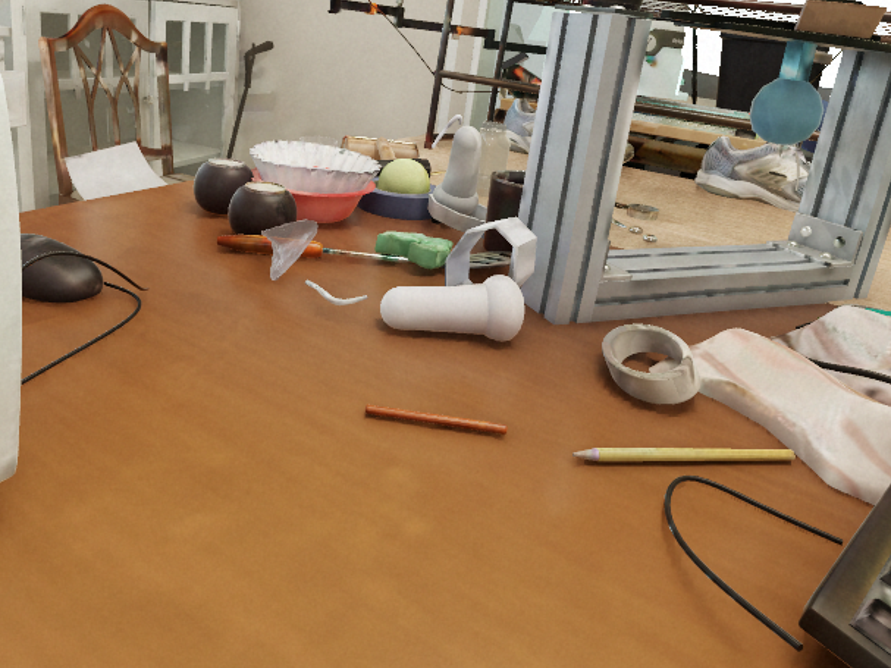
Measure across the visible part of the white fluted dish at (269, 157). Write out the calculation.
Physical size ≈ 13.8 cm
Edges: (252, 159), (374, 176)
Apparent size = √((374 - 252)² + (176 - 159)²) = 123 px
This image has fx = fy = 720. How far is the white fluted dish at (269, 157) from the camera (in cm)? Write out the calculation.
Depth = focal length · physical size / apparent size = 720 · 13.8 / 123 = 80.8 cm
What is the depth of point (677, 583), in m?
0.342
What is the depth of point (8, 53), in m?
1.919
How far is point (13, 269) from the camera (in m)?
0.295
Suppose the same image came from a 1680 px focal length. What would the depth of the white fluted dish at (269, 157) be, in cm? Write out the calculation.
Depth = focal length · physical size / apparent size = 1680 · 13.8 / 123 = 188.5 cm
